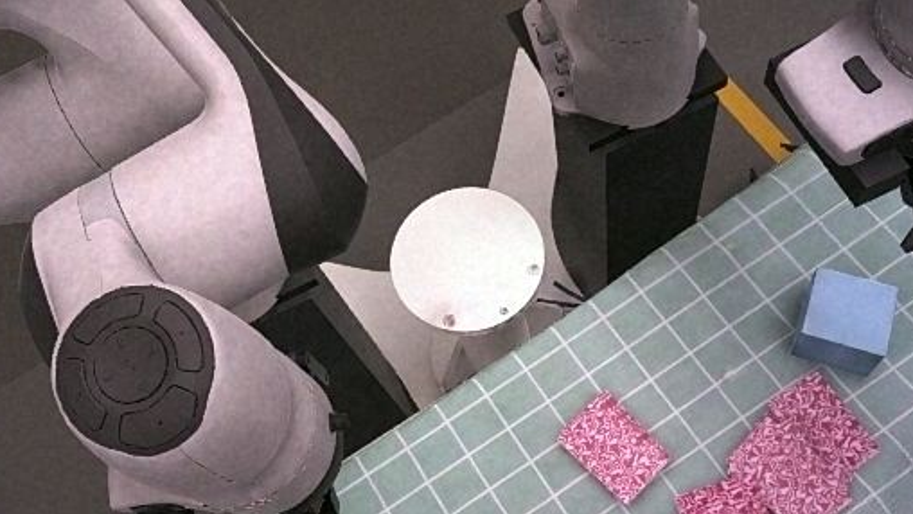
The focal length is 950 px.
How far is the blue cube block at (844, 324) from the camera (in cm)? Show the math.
True size ≈ 9.2 cm
Opposite edges: (833, 368), (857, 276)
Size in pixels = √((857 - 833)² + (368 - 276)²) = 95 px
Distance = focal length × true size / size in pixels = 950 × 9.2 / 95 = 92.0 cm
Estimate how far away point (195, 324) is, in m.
0.40
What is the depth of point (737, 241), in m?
0.97
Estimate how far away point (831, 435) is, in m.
0.87
